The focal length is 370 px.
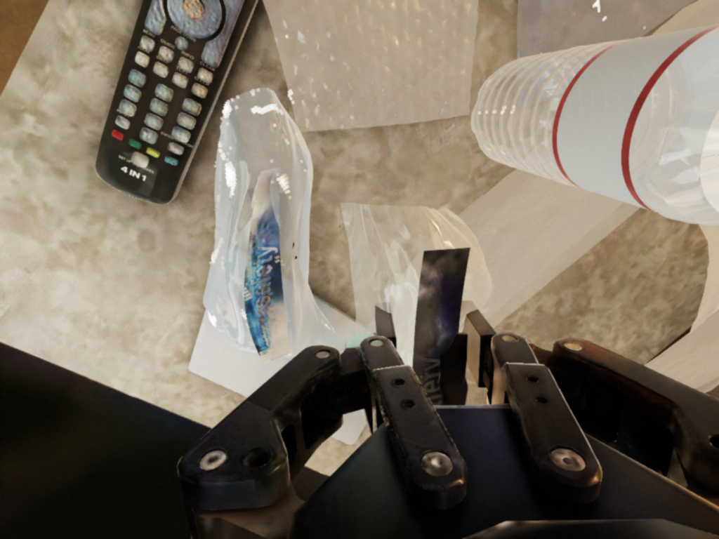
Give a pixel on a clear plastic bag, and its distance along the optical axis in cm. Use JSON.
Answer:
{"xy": [281, 323], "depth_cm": 22.8}

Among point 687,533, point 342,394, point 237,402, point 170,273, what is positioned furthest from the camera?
point 237,402

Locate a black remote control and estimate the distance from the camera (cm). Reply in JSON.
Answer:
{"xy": [154, 102], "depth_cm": 19.7}

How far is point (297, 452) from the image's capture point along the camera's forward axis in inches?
4.21

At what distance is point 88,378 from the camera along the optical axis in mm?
179

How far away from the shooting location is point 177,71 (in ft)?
0.641

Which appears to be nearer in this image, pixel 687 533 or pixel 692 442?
pixel 687 533

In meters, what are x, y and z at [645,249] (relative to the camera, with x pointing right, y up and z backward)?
(0.241, 0.017, -0.314)

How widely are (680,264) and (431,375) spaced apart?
31.1cm

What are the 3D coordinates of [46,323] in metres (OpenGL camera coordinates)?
(-0.226, -0.039, -0.269)

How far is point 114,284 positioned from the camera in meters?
0.264

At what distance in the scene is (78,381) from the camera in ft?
0.571

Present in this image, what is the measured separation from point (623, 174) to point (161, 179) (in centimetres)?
22.3

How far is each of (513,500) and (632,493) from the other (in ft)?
0.076

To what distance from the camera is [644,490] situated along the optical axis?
0.072 metres

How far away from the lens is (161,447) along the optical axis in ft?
0.570

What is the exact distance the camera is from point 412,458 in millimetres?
74

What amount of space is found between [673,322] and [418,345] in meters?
0.344

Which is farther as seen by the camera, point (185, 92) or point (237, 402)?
point (237, 402)
